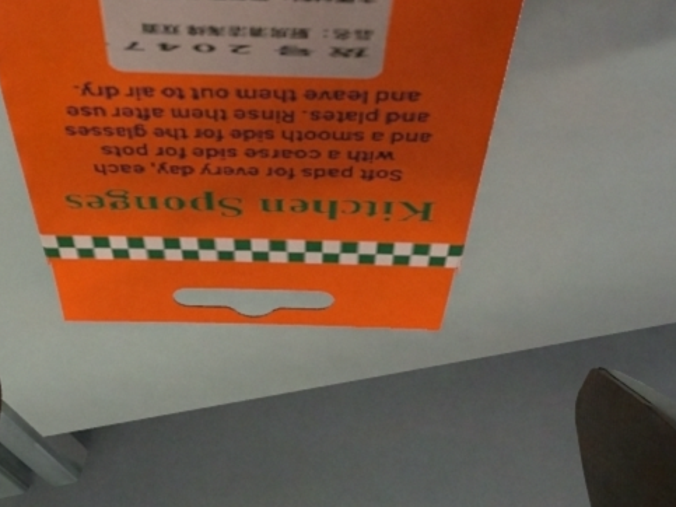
Which would the camera see as farther away: point [430, 492] or point [325, 210]?
point [430, 492]
Of point [191, 123] and point [392, 276], which sits deeper in the scene?
point [392, 276]
What depth does the camera see point [233, 244] at? Answer in metres. Leave out the unit.
0.160
Check whether point [669, 237] lies at a greater depth than point [37, 27]. True or false?
true
How long would a straight line from point [37, 27] to point [325, 210] be? Answer in metres. Leave out the unit.
0.052
